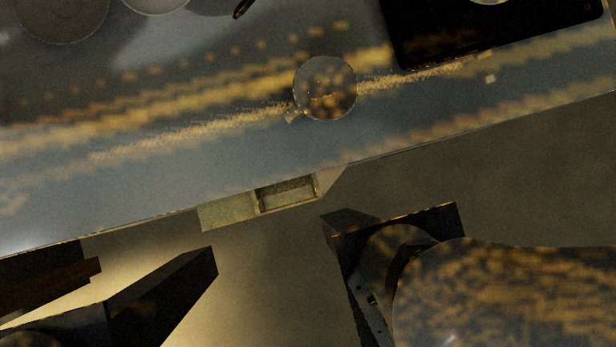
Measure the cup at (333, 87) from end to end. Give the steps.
True size: about 10.7 cm
Edge pixels: (292, 89), (359, 86)
Apparent size = sqrt((359 - 292)^2 + (89 - 86)^2) = 67 px
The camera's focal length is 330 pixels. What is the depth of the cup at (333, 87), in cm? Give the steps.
Distance from the camera = focal length * true size / apparent size = 330 * 10.7 / 67 = 52.7 cm
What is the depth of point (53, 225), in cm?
55.6
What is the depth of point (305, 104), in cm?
56.9
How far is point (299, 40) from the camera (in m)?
0.59
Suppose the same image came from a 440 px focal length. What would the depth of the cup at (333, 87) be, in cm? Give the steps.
Distance from the camera = focal length * true size / apparent size = 440 * 10.7 / 67 = 70.3 cm
